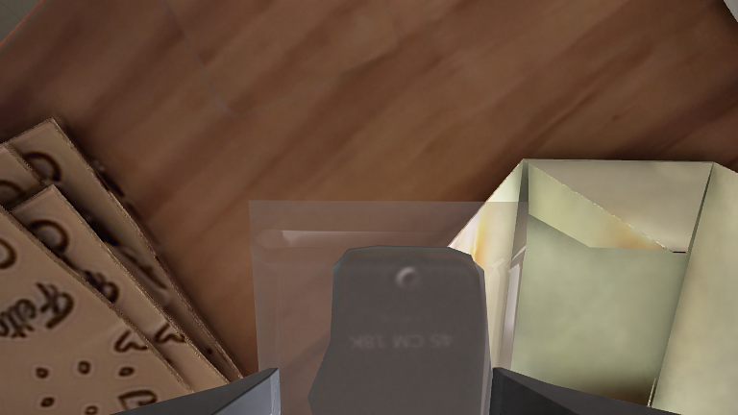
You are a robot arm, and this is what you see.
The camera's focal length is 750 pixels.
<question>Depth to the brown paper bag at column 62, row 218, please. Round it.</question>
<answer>29 cm</answer>
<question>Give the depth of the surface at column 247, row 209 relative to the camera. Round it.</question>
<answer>30 cm</answer>
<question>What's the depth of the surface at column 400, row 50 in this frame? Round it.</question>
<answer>27 cm</answer>
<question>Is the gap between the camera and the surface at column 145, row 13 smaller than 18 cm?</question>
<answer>no</answer>
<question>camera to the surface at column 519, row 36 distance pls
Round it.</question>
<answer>27 cm</answer>
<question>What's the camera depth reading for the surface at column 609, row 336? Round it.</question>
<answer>34 cm</answer>
